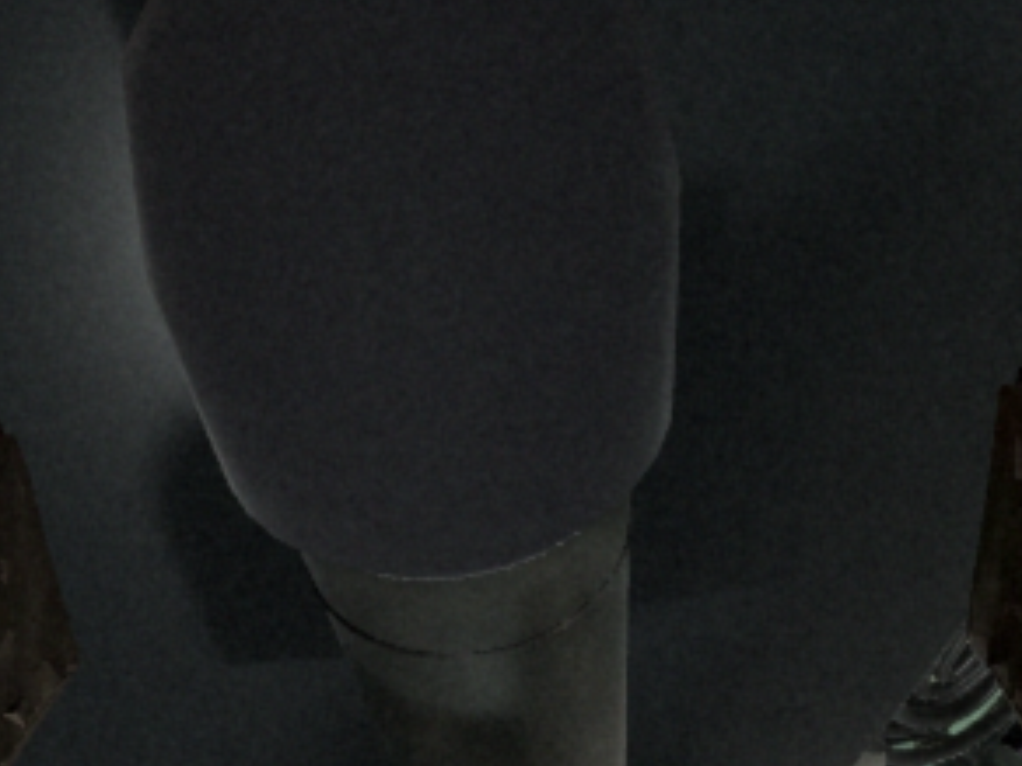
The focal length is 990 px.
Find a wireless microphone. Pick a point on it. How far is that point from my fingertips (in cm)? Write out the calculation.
Where the fingertips would meet: at (498, 546), depth ≈ 7.4 cm
Wireless microphone: at (502, 306), depth ≈ 7.6 cm
Forward = object depth − fingertip depth = 7.6 − 7.4 = 0.2 cm
Right of the fingertips ≈ 0.0 cm
Down from the fingertips ≈ -1.8 cm
Total distance = √(forward² + right² + down²) = √(0.2² + 0.0² + (-1.8)²) = 1.8 cm
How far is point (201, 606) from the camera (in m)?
0.17
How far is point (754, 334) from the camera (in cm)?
14.8
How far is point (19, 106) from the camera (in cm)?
11.0
